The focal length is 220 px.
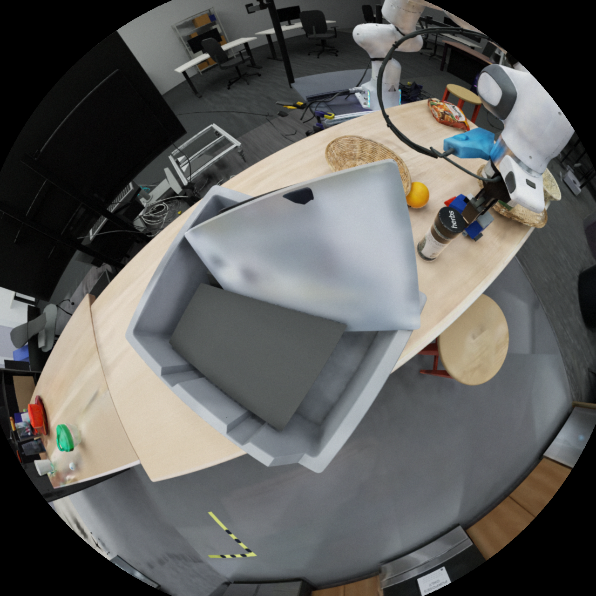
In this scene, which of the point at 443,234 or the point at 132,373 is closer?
the point at 443,234

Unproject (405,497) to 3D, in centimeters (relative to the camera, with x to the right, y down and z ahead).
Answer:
(76.8, 141.8, 100.2)

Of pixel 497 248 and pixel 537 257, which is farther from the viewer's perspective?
pixel 537 257

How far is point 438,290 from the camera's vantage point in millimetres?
373

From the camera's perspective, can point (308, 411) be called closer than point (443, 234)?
No

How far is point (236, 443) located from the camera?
21.7cm

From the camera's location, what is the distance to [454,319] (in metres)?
0.355

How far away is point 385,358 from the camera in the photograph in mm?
256

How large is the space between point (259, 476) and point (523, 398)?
211.5cm

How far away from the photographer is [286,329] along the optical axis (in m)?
0.292

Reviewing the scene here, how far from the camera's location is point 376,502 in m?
1.035

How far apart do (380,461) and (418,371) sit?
656mm

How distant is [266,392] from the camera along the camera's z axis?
0.277 metres

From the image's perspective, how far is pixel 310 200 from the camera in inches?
7.16

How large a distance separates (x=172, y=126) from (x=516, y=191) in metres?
1.440

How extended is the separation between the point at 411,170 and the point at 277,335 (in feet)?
1.653

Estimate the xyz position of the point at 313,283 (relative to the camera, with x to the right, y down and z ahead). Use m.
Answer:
(0.017, -0.017, 0.256)
